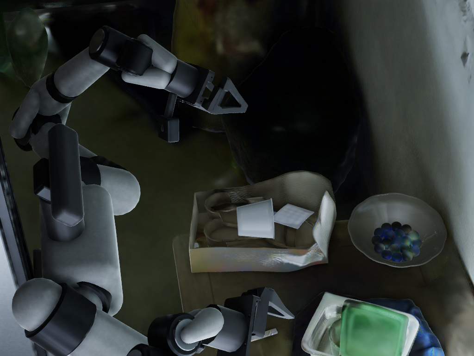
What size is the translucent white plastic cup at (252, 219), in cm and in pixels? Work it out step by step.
Actual span ≈ 7.7 cm
Edges: (237, 220), (273, 218)
Span in the image = √((273 − 237)² + (220 − 218)²) = 36 px
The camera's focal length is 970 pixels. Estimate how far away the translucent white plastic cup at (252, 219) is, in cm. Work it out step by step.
Depth = focal length × actual span ÷ span in the image = 970 × 7.7 ÷ 36 = 207.5 cm
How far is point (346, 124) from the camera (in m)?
2.618
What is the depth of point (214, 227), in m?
2.081
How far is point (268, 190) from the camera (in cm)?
214.7
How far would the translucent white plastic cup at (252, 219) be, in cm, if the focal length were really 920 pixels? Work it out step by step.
Depth = focal length × actual span ÷ span in the image = 920 × 7.7 ÷ 36 = 196.8 cm
